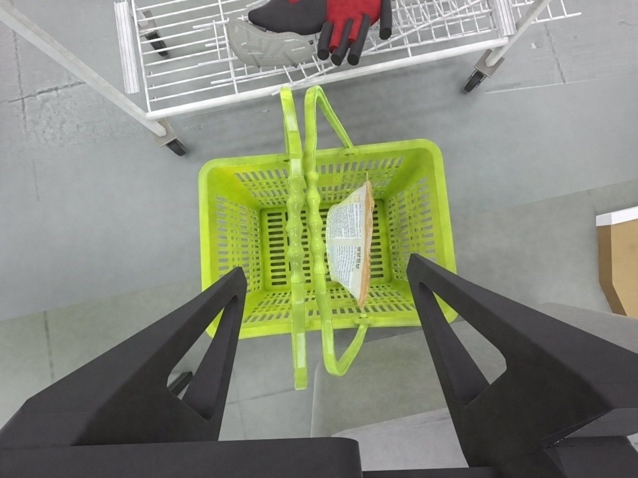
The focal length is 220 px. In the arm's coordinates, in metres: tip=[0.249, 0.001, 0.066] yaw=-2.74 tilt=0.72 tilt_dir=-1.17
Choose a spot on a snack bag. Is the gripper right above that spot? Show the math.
Snack bag: pixel (354, 258)
Spot straight below the gripper: (324, 264)
Offset right in the image ≈ 0.042 m
Offset up in the image ≈ -0.001 m
Image right, in the arm's axes = (cos(yaw), sin(yaw)) = (cos(-2.74), sin(-2.74)) = (-0.920, -0.391)
Image up, in the arm's axes = (-sin(yaw), cos(yaw)) = (0.391, -0.920)
Move = offset right · image right + offset up · image up = 0.042 · (-0.920, -0.391) + (-0.001) · (0.391, -0.920) = (-0.039, -0.016) m
Goal = tip + move = (0.249, 0.001) + (-0.039, -0.016) = (0.210, -0.015) m
Length of the move = √((-0.039)² + (-0.016)²) = 0.042 m
Lined up (within 0.02 m)? 0.042 ≥ 0.02, so no
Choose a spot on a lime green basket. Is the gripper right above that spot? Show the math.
Lime green basket: pixel (425, 164)
Spot straight below the gripper: (324, 264)
Offset right in the image ≈ 0.158 m
Offset up in the image ≈ 0.133 m
Image right, in the arm's axes = (cos(yaw), sin(yaw)) = (cos(-2.74), sin(-2.74)) = (-0.920, -0.391)
Image up, in the arm's axes = (-sin(yaw), cos(yaw)) = (0.391, -0.920)
Move = offset right · image right + offset up · image up = 0.158 · (-0.920, -0.391) + 0.133 · (0.391, -0.920) = (-0.093, -0.184) m
Goal = tip + move = (0.249, 0.001) + (-0.093, -0.184) = (0.156, -0.183) m
Length of the move = √((-0.093)² + (-0.184)²) = 0.206 m
Lined up (within 0.02 m)? 0.206 ≥ 0.02, so no
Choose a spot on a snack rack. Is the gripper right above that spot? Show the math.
Snack rack: pixel (36, 37)
Spot straight below the gripper: (324, 264)
Offset right in the image ≈ -0.312 m
Offset up in the image ≈ 0.268 m
Image right, in the arm's axes = (cos(yaw), sin(yaw)) = (cos(-2.74), sin(-2.74)) = (-0.920, -0.391)
Image up, in the arm's axes = (-sin(yaw), cos(yaw)) = (0.391, -0.920)
Move = offset right · image right + offset up · image up = -0.312 · (-0.920, -0.391) + 0.268 · (0.391, -0.920) = (0.392, -0.125) m
Goal = tip + move = (0.249, 0.001) + (0.392, -0.125) = (0.641, -0.124) m
Length of the move = √(0.392² + (-0.125)²) = 0.411 m
Lined up (within 0.02 m)? 0.411 ≥ 0.02, so no
